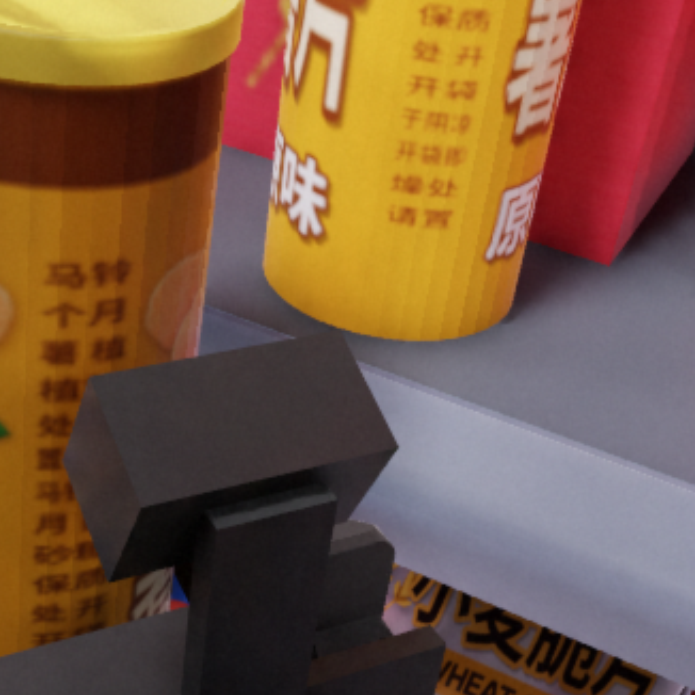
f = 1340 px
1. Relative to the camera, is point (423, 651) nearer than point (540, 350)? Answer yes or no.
yes
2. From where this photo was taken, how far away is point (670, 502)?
320 millimeters
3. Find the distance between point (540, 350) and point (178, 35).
166 millimeters
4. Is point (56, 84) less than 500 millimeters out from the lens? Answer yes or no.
yes
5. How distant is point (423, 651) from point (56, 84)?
124 millimeters
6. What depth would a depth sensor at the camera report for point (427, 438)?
337 millimeters
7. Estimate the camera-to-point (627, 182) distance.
397 millimeters
